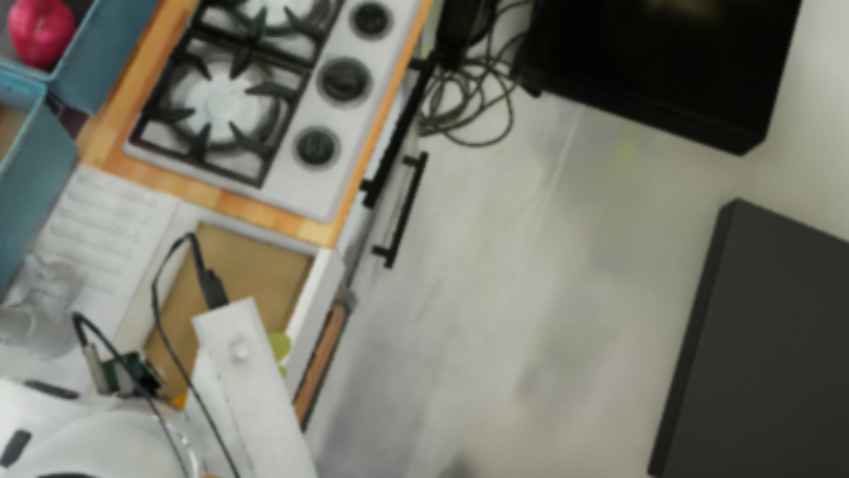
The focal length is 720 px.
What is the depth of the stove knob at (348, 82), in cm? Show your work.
True size ≈ 4.2 cm
Opposite edges: (323, 82), (364, 82)
Apparent size = 364 - 323 = 41 px
Distance = focal length × true size / apparent size = 720 × 4.2 / 41 = 73.8 cm
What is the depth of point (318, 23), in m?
0.781
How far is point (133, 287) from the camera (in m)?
0.695
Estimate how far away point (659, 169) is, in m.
1.435
